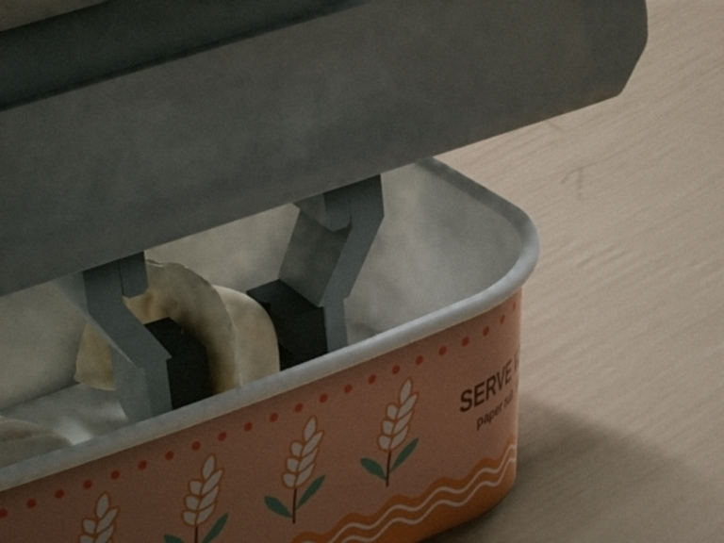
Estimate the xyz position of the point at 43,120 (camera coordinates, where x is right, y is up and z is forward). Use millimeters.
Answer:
(-61, 29, 545)

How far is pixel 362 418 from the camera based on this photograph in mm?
564

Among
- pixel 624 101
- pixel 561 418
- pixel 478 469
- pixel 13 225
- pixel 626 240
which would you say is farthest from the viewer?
pixel 624 101

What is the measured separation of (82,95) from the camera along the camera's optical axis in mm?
547

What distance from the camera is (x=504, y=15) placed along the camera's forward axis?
0.590m

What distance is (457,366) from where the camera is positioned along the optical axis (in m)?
0.573

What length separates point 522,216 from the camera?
0.597 meters

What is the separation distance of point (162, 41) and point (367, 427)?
86mm

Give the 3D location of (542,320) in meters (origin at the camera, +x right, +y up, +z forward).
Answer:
(0.042, -0.012, 0.673)

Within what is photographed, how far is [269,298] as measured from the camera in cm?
61.0

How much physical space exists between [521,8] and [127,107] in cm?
9.0

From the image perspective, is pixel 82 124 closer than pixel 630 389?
Yes

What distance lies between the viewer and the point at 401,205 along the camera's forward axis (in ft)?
2.097

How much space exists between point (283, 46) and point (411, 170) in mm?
75

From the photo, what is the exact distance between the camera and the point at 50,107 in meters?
0.544

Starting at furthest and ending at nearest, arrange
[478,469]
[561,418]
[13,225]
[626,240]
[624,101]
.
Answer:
[624,101], [626,240], [561,418], [478,469], [13,225]

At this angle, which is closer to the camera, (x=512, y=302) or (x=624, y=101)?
(x=512, y=302)

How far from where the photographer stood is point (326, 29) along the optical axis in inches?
22.42

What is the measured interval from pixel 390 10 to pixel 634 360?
0.119 metres

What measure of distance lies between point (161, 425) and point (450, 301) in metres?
0.113

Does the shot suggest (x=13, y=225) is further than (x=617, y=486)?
No

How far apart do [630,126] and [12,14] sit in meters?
0.274

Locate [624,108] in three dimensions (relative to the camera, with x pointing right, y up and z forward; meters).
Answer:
(0.072, 0.044, 0.780)
